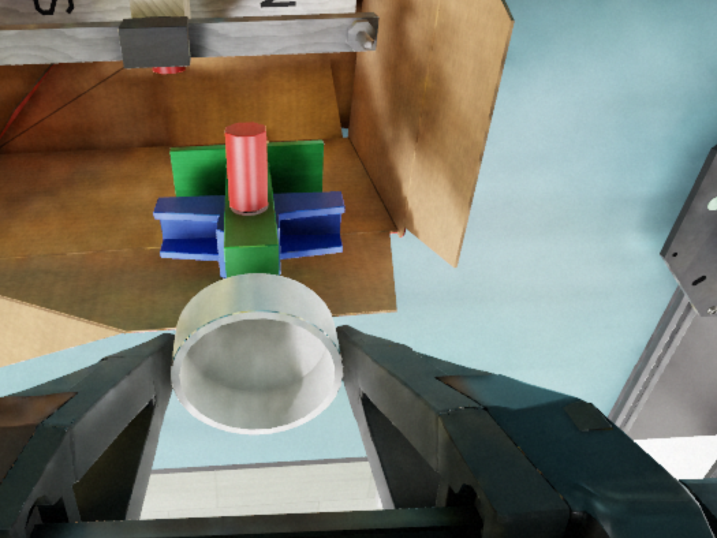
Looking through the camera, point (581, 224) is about 48.3 cm away.
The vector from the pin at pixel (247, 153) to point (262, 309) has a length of 6.2 cm.
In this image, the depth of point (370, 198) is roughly 31.5 cm.
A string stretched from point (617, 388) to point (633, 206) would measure 21.1 cm.
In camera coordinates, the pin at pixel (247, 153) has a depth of 17.6 cm.
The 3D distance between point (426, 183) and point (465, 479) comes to 18.0 cm.
